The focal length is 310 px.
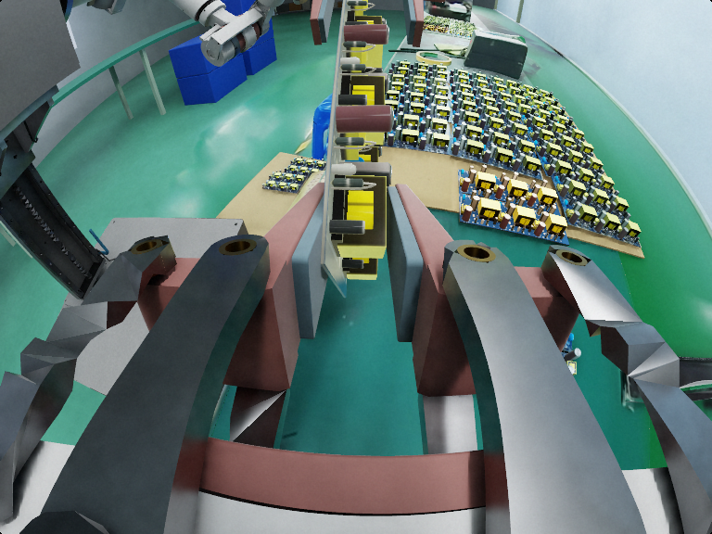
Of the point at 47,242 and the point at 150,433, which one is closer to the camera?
the point at 150,433

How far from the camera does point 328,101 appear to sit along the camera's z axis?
3.655 feet

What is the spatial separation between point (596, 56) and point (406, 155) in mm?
1203

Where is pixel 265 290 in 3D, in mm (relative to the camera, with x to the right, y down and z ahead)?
(-13, 3, 42)

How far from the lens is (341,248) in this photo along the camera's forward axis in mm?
86

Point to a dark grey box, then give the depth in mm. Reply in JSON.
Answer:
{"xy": [484, 44], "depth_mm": 583}

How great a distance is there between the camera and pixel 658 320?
22.8cm

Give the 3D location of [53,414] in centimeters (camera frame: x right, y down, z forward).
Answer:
(-3.0, 1.5, 1.7)

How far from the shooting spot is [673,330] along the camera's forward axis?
0.713 ft

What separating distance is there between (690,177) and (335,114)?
86.7 cm

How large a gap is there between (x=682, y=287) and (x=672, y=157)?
0.508 metres

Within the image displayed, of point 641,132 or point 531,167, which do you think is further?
point 641,132

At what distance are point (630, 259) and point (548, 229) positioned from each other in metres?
0.141

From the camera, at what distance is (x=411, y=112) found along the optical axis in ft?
1.382

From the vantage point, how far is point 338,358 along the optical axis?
0.226 meters

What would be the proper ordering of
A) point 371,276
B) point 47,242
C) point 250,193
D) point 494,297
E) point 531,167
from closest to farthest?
point 494,297
point 371,276
point 531,167
point 47,242
point 250,193

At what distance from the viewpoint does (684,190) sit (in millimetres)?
389

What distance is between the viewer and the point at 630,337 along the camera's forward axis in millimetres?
24

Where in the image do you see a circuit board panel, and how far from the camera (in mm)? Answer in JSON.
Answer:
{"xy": [356, 180], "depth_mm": 73}
